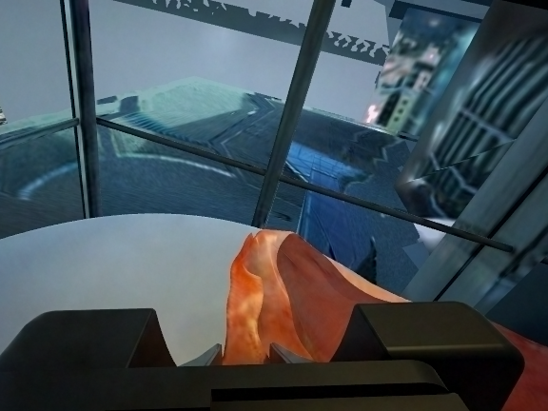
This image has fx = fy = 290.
what's the real distance pixel (503, 281) to pixel (67, 301)
Answer in centimetres.
about 146 centimetres
Between pixel (67, 301) and pixel (271, 193), which is nearer the lens?
pixel (67, 301)
Depth of pixel (234, 165) from the viewer? Answer in centimetres.
about 125 centimetres
Range to pixel (9, 248)? Answer in centimetres.
about 42 centimetres
If you measured straight from pixel (153, 227) to pixel (9, 248) with a ruler, what would you get? Answer in centimetres.
about 23 centimetres
